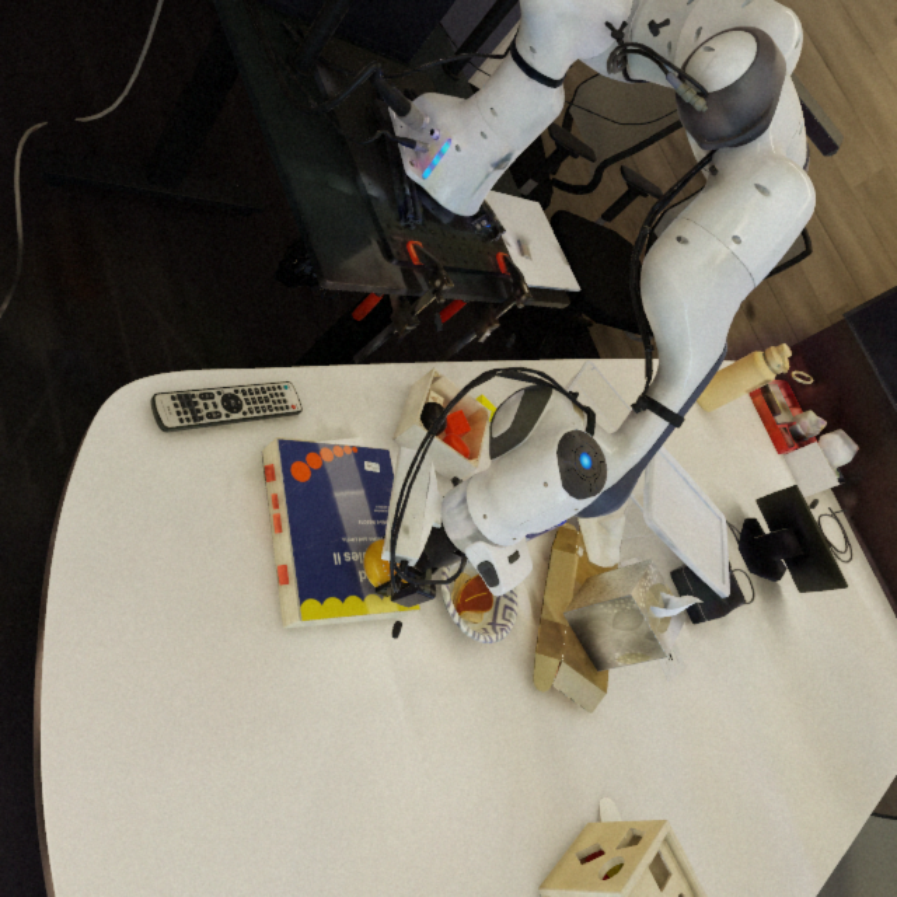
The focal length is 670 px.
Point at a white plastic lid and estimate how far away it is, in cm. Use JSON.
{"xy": [677, 520], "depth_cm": 130.8}
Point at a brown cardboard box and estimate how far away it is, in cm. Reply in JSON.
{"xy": [573, 669], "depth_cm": 104.3}
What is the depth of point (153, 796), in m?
0.67
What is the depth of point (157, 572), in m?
0.76
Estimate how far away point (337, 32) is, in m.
1.18
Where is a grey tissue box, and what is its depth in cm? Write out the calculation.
Position in the image: (624, 614)
Endpoints: (599, 573), (650, 660)
Size in the image = sqrt((650 - 599)^2 + (660 - 573)^2) = 101 px
True size: about 16.1 cm
Distance = focal length * true size / size in the image = 670 * 16.1 / 101 = 106.8 cm
